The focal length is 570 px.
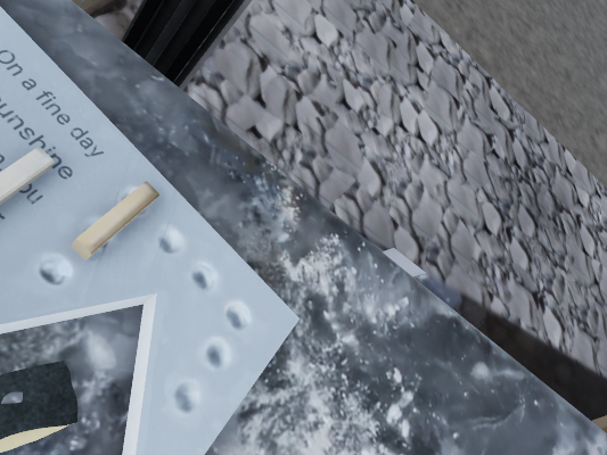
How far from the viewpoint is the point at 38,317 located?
0.22 metres

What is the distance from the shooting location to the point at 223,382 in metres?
0.26

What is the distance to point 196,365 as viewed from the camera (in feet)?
0.84

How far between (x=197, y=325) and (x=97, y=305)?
46 mm

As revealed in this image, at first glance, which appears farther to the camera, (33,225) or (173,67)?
(173,67)

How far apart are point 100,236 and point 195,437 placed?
9.5 cm

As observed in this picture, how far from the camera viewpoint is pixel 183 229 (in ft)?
0.91

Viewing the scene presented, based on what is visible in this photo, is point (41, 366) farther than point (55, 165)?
No

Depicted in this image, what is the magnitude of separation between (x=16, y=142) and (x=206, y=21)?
0.50 meters

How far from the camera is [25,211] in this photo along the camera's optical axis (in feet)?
0.77

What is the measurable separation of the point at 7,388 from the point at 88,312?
4.2 centimetres

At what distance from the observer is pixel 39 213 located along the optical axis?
23.8 centimetres

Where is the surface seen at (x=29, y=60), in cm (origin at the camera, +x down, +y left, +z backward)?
(-7.7, 12.7, -26.1)

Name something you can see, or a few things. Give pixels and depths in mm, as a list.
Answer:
- small black sandpaper scrap (9, 423): 213 mm
- short wooden stick (119, 214): 249 mm

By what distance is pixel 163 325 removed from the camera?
0.25 meters

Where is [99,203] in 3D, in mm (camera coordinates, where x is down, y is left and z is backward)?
(-11, 92, -256)

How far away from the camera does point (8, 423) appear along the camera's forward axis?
0.697ft

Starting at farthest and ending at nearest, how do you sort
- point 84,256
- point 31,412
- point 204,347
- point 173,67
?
point 173,67, point 204,347, point 84,256, point 31,412
